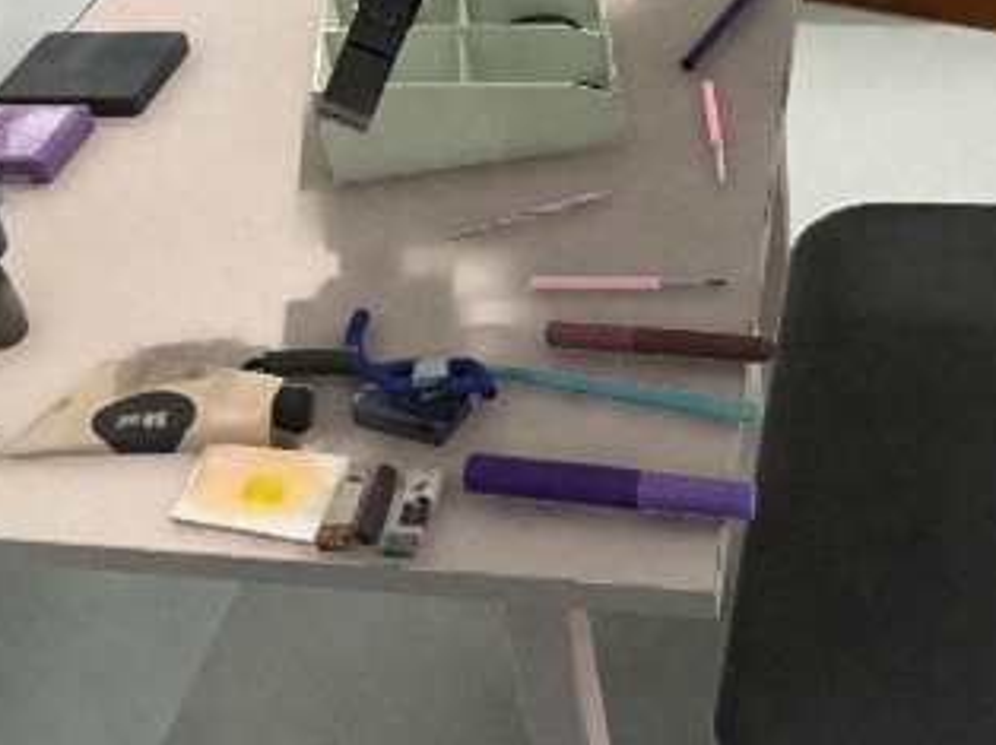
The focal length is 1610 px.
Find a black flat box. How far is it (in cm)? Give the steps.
Pixel: (115, 64)
Edges: (9, 74), (171, 74)
Span in the image = 171 − 9 = 162 px
Real span ≈ 11.4 cm
Depth = focal length × real span ÷ span in the image = 1610 × 11.4 ÷ 162 = 113.3 cm
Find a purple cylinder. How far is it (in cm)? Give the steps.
Pixel: (515, 483)
Edges: (463, 472), (637, 489)
Span in the image = √((637 − 463)² + (489 − 472)²) = 175 px
Real span ≈ 7.5 cm
Depth = focal length × real span ÷ span in the image = 1610 × 7.5 ÷ 175 = 69.0 cm
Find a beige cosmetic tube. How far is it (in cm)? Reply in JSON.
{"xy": [160, 394], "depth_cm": 77.0}
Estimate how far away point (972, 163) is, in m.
1.85
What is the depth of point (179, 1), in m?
1.17
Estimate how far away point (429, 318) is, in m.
0.81
